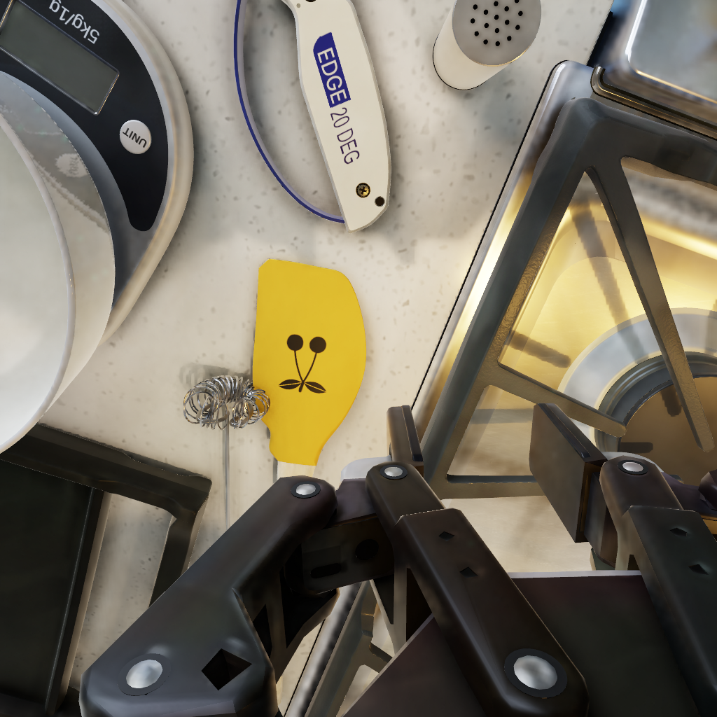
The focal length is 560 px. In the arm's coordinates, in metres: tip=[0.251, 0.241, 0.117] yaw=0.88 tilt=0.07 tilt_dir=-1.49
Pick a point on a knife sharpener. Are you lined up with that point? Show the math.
Knife sharpener: at (344, 90)
Spot straight below the gripper: (430, 305)
Gap right in the image ≈ -0.043 m
Gap up in the image ≈ 0.106 m
Image right, in the arm's axes = (cos(yaw), sin(yaw)) = (cos(0.88), sin(0.88)) = (0.637, 0.771)
Image up, in the arm's axes = (-sin(yaw), cos(yaw)) = (-0.771, 0.637)
Move = gap right * image right + gap up * image up = -0.043 * (0.637, 0.771) + 0.106 * (-0.771, 0.637) = (-0.109, 0.034) m
Target = tip + move = (0.251, 0.241) + (-0.109, 0.034) = (0.142, 0.275) m
Distance to move = sqrt((-0.109)^2 + 0.034^2) = 0.114 m
Lined up (within 0.02 m)? 0.114 >= 0.02, so no
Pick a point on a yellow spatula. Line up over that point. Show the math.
Yellow spatula: at (326, 368)
Spot straight below the gripper: (430, 305)
Gap right in the image ≈ -0.056 m
Gap up in the image ≈ -0.033 m
Image right, in the arm's axes = (cos(yaw), sin(yaw)) = (cos(0.88), sin(0.88)) = (0.637, 0.771)
Image up, in the arm's axes = (-sin(yaw), cos(yaw)) = (-0.771, 0.637)
Move = gap right * image right + gap up * image up = -0.056 * (0.637, 0.771) + (-0.033) * (-0.771, 0.637) = (-0.010, -0.064) m
Target = tip + move = (0.251, 0.241) + (-0.010, -0.064) = (0.241, 0.177) m
Distance to move = sqrt((-0.010)^2 + (-0.064)^2) = 0.065 m
Lined up to begin with (within 0.02 m)? 0.065 >= 0.02, so no
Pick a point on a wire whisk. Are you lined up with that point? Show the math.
Wire whisk: at (223, 398)
Spot straight below the gripper: (430, 305)
Gap right in the image ≈ -0.111 m
Gap up in the image ≈ -0.044 m
Image right, in the arm's axes = (cos(yaw), sin(yaw)) = (cos(0.88), sin(0.88)) = (0.637, 0.771)
Image up, in the arm's axes = (-sin(yaw), cos(yaw)) = (-0.771, 0.637)
Move = gap right * image right + gap up * image up = -0.111 * (0.637, 0.771) + (-0.044) * (-0.771, 0.637) = (-0.037, -0.114) m
Target = tip + move = (0.251, 0.241) + (-0.037, -0.114) = (0.214, 0.127) m
Distance to move = sqrt((-0.037)^2 + (-0.114)^2) = 0.120 m
Lined up (within 0.02 m)? 0.120 >= 0.02, so no
